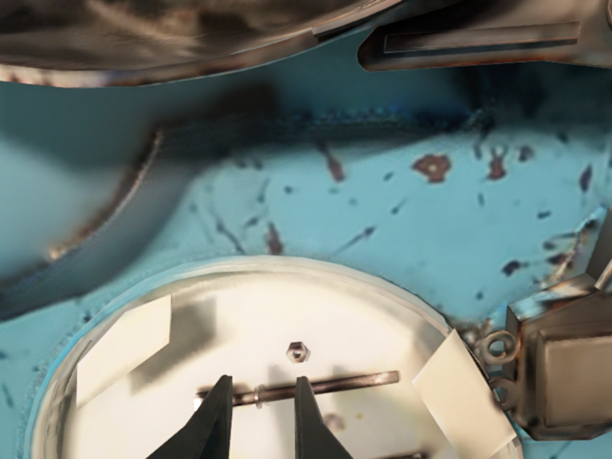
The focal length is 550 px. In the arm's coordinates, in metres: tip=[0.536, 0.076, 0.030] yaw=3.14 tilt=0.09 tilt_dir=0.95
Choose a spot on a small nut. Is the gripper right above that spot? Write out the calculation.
Small nut: pixel (302, 351)
Spot straight below the gripper: (277, 367)
Error right in the picture ≈ 0.008 m
Error up in the picture ≈ 0.009 m
Picture right, in the arm's axes = (cos(yaw), sin(yaw)) = (cos(3.14), sin(3.14)) = (-1.000, 0.002)
Picture up, in the arm's axes = (-sin(yaw), cos(yaw)) = (-0.002, -1.000)
Move = error right × picture right + error up × picture up = 0.008 × (-1.000, 0.002) + 0.009 × (-0.002, -1.000) = (-0.008, -0.009) m
Target = tip + move = (0.536, 0.076) + (-0.008, -0.009) = (0.528, 0.067) m
Length of the move = √((-0.008)² + (-0.009)²) = 0.012 m
Lined up (within 0.02 m)? 0.012 < 0.02, so yes
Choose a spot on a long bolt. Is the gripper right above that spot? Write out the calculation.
Long bolt: pixel (371, 382)
Spot straight below the gripper: (277, 367)
Error right in the picture ≈ 0.031 m
Error up in the picture ≈ -0.002 m
Picture right, in the arm's axes = (cos(yaw), sin(yaw)) = (cos(3.14), sin(3.14)) = (-1.000, 0.002)
Picture up, in the arm's axes = (-sin(yaw), cos(yaw)) = (-0.002, -1.000)
Move = error right × picture right + error up × picture up = 0.031 × (-1.000, 0.002) + (-0.002) × (-0.002, -1.000) = (-0.031, 0.002) m
Target = tip + move = (0.536, 0.076) + (-0.031, 0.002) = (0.505, 0.078) m
Length of the move = √((-0.031)² + 0.002²) = 0.031 m
Lined up (within 0.02 m)? 0.031 ≥ 0.02, so no
